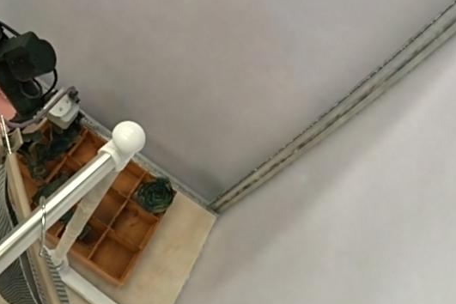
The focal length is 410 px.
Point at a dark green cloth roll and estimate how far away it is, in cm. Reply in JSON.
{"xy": [153, 191], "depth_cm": 90.3}
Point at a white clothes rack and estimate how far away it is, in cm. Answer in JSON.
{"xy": [57, 203], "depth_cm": 32.8}
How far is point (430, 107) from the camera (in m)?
0.472
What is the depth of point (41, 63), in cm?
61.1
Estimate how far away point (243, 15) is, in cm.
69.2
